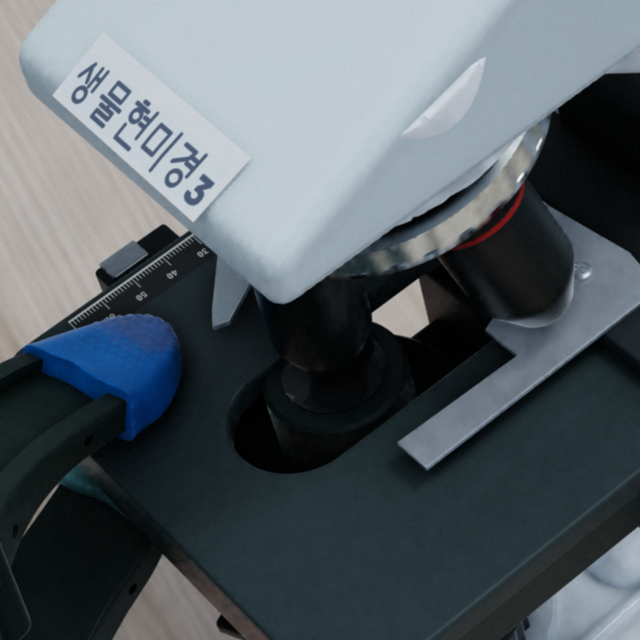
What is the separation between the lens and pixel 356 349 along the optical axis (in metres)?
0.485

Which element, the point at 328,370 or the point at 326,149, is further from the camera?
the point at 328,370

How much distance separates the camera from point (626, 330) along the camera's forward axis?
0.487 meters

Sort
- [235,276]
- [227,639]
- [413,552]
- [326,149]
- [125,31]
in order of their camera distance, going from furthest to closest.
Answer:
[227,639] > [235,276] > [413,552] > [125,31] > [326,149]

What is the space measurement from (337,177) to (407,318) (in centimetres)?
34.4

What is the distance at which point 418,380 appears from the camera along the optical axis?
52.8 centimetres

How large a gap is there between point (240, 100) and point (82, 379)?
0.321 ft

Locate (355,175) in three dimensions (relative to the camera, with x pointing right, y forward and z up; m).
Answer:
(0.006, 0.402, 0.026)

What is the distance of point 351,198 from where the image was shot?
1.325ft

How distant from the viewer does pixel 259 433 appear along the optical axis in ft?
1.729

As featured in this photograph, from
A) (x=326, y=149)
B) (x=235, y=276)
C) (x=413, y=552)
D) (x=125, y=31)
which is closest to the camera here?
(x=326, y=149)

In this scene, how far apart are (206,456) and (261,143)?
10.4 cm

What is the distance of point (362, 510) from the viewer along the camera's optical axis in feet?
1.564

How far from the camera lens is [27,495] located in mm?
461

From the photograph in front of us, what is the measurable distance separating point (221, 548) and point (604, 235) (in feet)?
0.379

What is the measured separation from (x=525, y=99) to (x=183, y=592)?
307 millimetres

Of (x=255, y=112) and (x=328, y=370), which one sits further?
(x=328, y=370)

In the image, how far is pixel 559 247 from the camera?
46.4cm

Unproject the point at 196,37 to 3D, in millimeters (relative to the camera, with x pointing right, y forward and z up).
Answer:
(-23, 429, 53)

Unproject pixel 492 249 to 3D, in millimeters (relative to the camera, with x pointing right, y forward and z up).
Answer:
(34, 453, 14)

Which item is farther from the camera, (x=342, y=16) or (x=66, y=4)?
(x=66, y=4)

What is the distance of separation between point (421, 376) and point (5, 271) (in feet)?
0.971

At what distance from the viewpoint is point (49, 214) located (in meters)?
0.806
